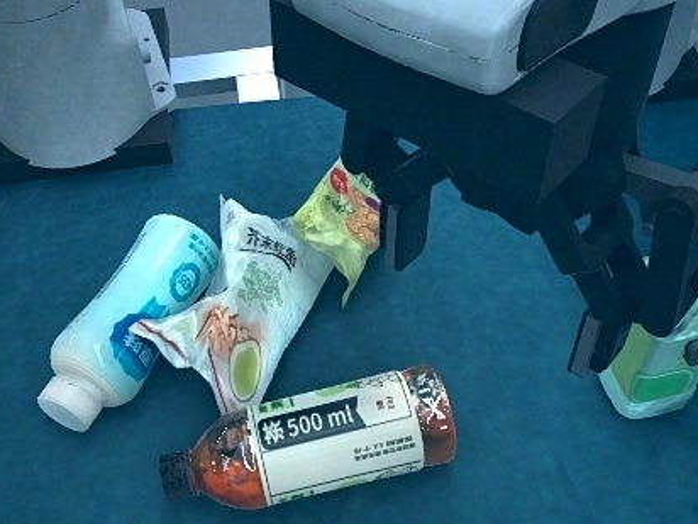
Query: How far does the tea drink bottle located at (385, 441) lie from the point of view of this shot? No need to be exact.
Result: 0.56 m from the camera.
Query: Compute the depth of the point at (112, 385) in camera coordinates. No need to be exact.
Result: About 0.61 m.
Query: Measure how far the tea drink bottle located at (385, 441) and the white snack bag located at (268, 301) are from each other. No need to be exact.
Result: Straight line: 0.15 m.
